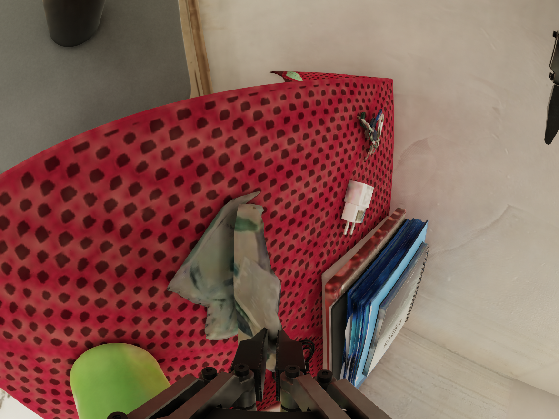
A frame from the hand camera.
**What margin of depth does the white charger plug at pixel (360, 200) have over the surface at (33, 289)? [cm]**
19.8 cm

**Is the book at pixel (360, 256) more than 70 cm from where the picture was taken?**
Nope

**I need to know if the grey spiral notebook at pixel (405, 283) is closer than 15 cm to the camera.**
Nope

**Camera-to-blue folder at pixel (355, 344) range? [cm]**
33.1 cm

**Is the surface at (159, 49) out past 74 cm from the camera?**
Nope

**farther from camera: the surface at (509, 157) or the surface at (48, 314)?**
The surface at (509, 157)

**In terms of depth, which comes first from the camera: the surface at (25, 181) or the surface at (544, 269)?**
The surface at (25, 181)

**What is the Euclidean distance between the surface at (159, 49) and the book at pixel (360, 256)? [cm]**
64.5 cm

